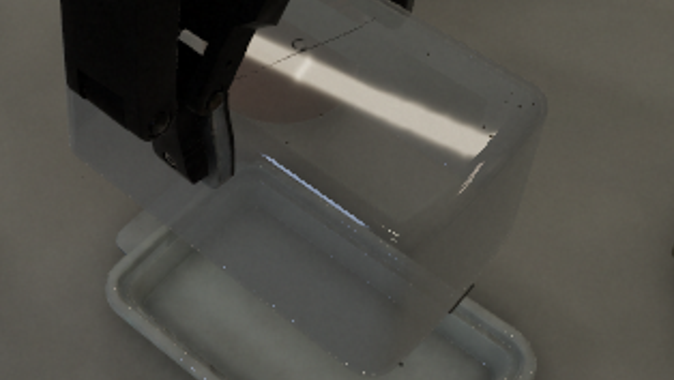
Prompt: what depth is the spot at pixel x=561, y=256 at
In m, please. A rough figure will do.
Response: about 0.42 m

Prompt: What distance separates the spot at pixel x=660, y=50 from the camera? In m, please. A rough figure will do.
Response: about 0.51 m

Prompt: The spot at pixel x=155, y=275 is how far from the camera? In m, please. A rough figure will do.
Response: about 0.39 m

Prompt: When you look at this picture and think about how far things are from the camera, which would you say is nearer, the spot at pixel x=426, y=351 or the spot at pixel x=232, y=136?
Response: the spot at pixel x=232, y=136

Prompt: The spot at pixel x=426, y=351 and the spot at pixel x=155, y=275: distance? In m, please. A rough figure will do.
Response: about 0.12 m

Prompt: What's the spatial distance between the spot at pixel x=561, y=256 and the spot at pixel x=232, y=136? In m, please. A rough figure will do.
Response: about 0.23 m

